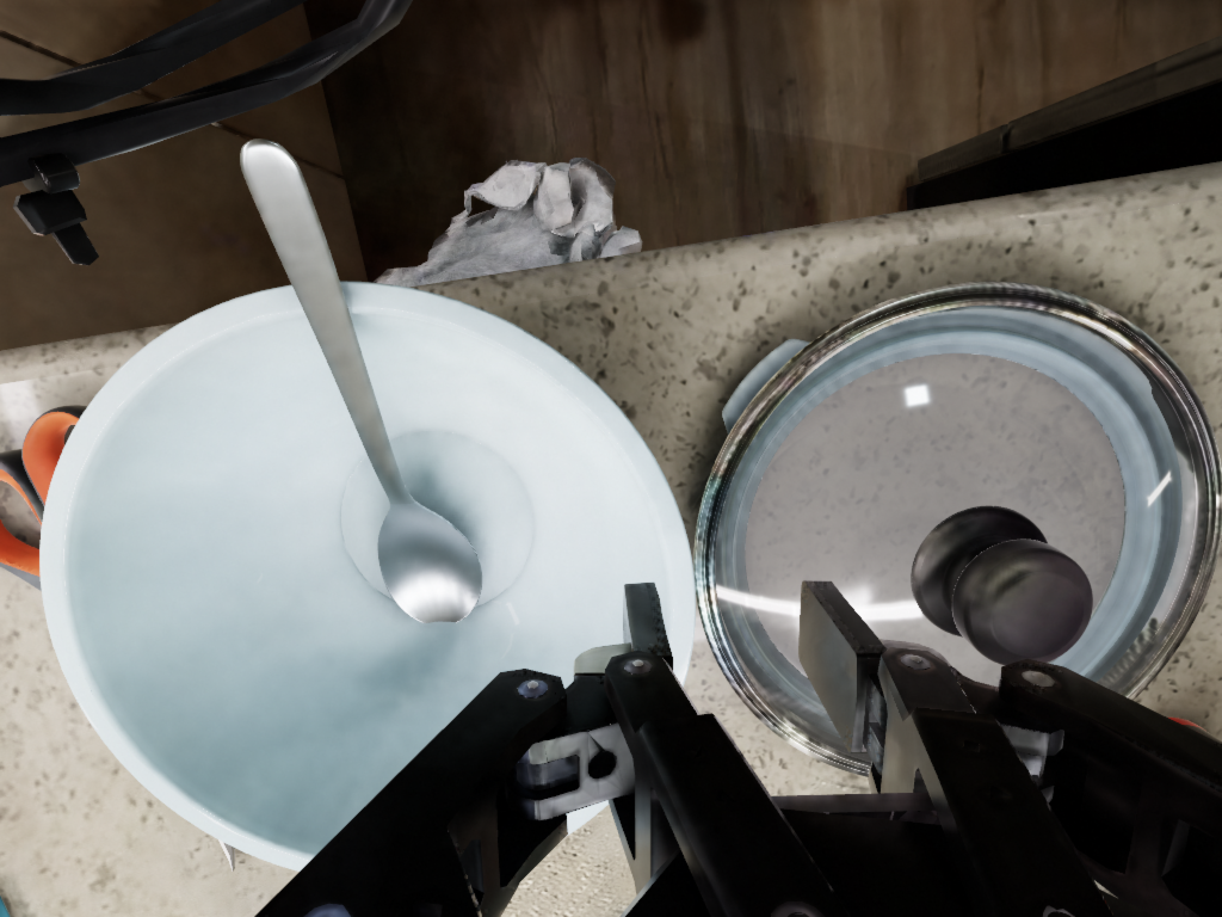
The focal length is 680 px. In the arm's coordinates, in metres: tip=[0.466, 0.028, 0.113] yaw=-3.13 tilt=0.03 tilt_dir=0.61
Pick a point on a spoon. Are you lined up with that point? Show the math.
Spoon: at (420, 570)
Spot straight below the gripper: (679, 492)
Gap right in the picture ~ -0.103 m
Gap up in the picture ~ -0.030 m
Picture right, in the arm's axes = (cos(yaw), sin(yaw)) = (cos(-3.13), sin(-3.13)) = (-1.000, -0.012)
Picture up, in the arm's axes = (-sin(yaw), cos(yaw)) = (0.012, -1.000)
Move = gap right * picture right + gap up * picture up = -0.103 * (-1.000, -0.012) + (-0.030) * (0.012, -1.000) = (0.103, 0.031) m
New position = tip + move = (0.466, 0.028) + (0.103, 0.031) = (0.569, 0.059) m
Length of the move = sqrt(0.103**2 + 0.031**2) = 0.108 m
Lined up (within 0.02 m)? 0.108 >= 0.02, so no
